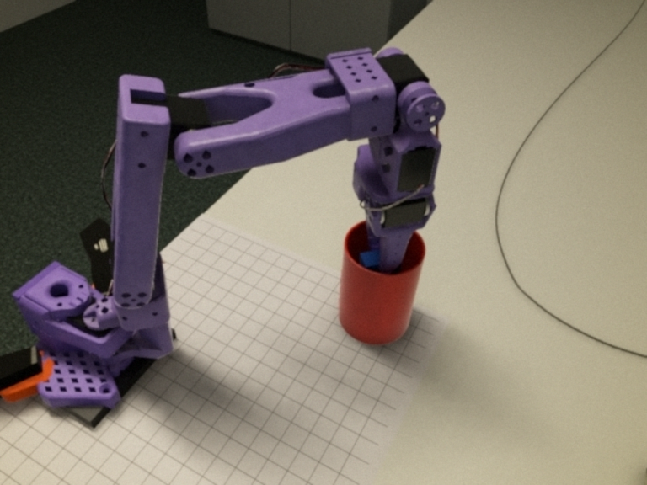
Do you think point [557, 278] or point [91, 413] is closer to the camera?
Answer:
point [91, 413]
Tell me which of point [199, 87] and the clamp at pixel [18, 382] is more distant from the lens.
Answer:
point [199, 87]
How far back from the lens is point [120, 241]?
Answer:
322 mm
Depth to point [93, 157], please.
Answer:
1888 mm
